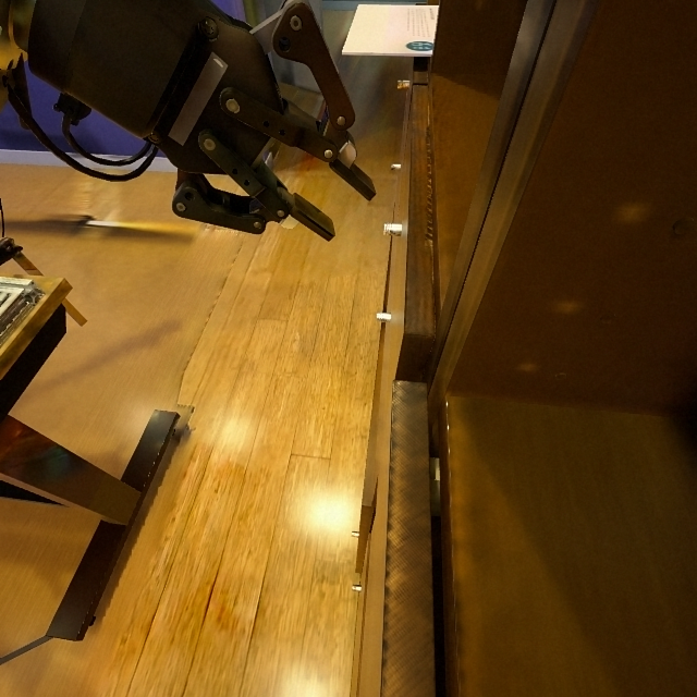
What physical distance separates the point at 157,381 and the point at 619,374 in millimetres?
1564

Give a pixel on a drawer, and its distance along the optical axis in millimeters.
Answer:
(411, 357), 209 millimeters

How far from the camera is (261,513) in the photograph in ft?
3.795

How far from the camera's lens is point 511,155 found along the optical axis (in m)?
0.097

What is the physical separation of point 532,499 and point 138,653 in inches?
49.32

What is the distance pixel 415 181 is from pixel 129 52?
19.0 cm

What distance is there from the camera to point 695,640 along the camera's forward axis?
0.356 ft

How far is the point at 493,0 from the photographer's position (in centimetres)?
33.6

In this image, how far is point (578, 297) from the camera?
0.353ft

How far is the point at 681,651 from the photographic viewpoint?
0.107 m

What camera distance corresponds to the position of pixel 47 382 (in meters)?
1.451

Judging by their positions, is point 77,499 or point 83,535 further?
point 83,535

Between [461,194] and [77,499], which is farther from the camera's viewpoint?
[77,499]

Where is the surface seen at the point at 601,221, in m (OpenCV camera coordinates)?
(0.060, -0.030, 0.089)

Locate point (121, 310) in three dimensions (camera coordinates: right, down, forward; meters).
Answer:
(-1.016, -0.168, 1.675)

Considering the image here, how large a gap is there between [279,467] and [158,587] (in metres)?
0.450

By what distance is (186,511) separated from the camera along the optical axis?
1.163 metres

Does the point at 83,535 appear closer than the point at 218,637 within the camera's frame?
No
